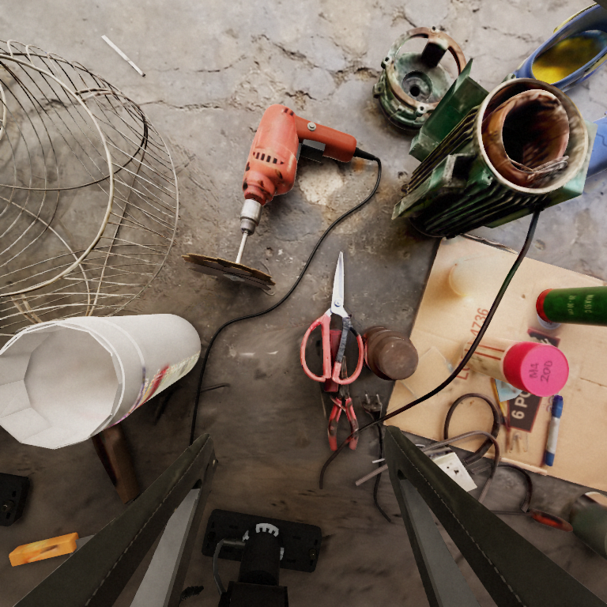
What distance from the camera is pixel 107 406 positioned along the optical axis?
0.261 metres

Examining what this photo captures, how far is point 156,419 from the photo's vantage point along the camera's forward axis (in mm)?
352

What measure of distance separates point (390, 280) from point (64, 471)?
66.0 cm

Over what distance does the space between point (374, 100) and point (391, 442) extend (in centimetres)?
54.5

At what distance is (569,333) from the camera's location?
39.7 cm

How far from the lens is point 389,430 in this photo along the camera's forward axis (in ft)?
0.273

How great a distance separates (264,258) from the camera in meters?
0.367

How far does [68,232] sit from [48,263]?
2.45 inches

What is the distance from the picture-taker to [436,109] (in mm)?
283

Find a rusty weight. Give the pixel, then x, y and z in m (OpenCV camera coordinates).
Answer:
(392,358), at (0.136, 0.084, 0.307)

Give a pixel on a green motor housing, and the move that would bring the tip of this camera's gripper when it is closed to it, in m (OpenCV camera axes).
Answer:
(477, 182), offset (0.199, -0.197, 0.141)

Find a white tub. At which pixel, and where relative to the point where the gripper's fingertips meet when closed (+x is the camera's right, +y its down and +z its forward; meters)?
[90,378], offset (-0.291, 0.043, 0.189)

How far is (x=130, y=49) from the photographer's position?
0.359 meters

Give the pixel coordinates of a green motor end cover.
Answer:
(403, 77)

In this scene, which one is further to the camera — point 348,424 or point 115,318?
point 348,424

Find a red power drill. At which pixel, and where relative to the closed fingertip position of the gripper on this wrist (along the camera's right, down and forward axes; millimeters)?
(274, 141), offset (-43, -307, 220)

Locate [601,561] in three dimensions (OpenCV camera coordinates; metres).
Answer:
(0.588, 0.510, 0.398)

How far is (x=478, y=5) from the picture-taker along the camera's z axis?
15.72 inches

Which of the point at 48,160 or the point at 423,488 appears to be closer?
the point at 423,488

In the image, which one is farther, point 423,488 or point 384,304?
point 384,304

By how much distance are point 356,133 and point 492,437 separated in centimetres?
61.6

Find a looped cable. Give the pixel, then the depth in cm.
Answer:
[495,429], 37.3 cm

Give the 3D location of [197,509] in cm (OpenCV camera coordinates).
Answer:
(-3.8, 7.3, 7.2)
